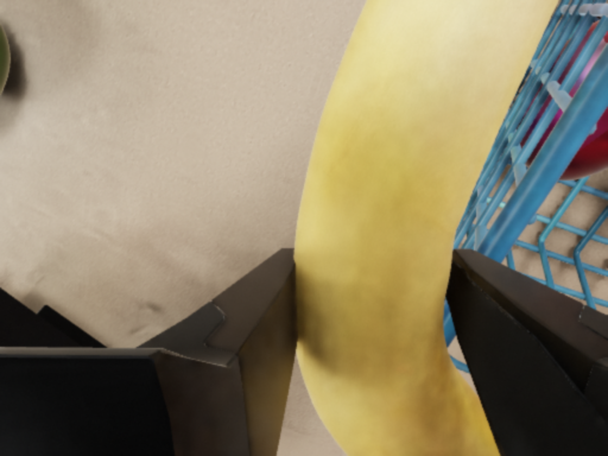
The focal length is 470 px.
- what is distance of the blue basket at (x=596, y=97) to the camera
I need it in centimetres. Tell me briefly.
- It's roughly 12.2 centimetres from the lens.
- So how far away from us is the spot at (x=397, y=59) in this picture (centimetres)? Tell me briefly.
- It's about 7.2 centimetres away.
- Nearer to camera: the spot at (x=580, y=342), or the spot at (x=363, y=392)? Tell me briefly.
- It's the spot at (x=580, y=342).
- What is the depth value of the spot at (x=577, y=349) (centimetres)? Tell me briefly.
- Depth: 6.1 centimetres.
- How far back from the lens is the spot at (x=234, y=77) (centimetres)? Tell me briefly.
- The depth is 30.2 centimetres.
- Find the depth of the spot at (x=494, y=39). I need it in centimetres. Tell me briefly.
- Estimated at 6.9 centimetres.
